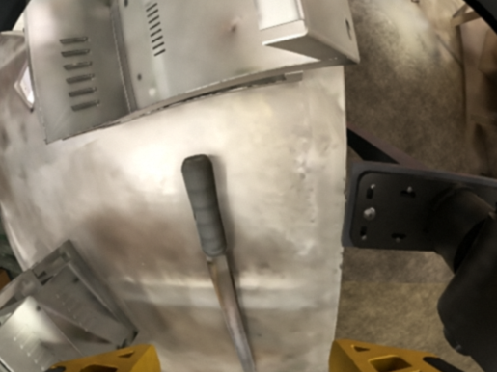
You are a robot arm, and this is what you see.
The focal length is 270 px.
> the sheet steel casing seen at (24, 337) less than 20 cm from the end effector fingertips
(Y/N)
N
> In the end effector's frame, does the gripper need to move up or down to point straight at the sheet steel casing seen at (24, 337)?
down
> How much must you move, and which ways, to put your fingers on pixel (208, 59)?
2.3 cm left, 12.9 cm up, 13.0 cm forward
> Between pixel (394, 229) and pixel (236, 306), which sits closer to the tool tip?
pixel (394, 229)
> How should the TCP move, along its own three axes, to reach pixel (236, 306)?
1.1 cm left, 15.1 cm down, 22.8 cm forward
